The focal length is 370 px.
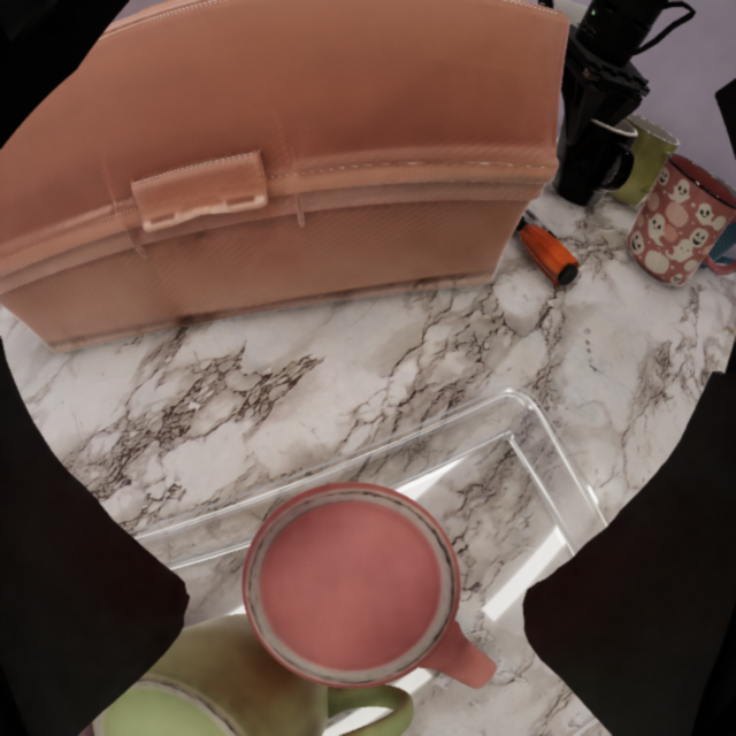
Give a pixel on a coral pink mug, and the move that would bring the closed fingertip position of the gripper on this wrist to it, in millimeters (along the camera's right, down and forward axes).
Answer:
[314, 569], offset (-11, 1, 11)

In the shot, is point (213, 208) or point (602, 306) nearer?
point (213, 208)

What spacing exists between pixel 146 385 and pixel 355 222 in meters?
0.182

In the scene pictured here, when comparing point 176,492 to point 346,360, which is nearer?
point 176,492

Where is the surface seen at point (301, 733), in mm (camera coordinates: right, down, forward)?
(-22, 120, 79)

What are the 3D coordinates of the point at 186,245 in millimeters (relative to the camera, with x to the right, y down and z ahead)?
(-107, -72, 195)

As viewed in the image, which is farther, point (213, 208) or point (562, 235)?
point (562, 235)

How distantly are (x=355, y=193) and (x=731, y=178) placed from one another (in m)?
0.575

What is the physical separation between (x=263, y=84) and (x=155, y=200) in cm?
7.9

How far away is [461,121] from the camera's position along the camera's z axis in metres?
0.158

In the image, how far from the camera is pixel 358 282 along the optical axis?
257mm

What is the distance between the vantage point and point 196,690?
2.66 inches

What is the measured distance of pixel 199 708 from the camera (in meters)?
0.064

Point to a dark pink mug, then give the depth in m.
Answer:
(662, 238), 0.265 m

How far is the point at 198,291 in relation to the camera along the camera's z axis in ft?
0.756

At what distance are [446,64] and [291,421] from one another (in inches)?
8.46

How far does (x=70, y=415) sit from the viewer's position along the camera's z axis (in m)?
0.219

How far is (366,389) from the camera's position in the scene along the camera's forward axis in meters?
0.236

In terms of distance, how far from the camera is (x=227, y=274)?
0.733 feet
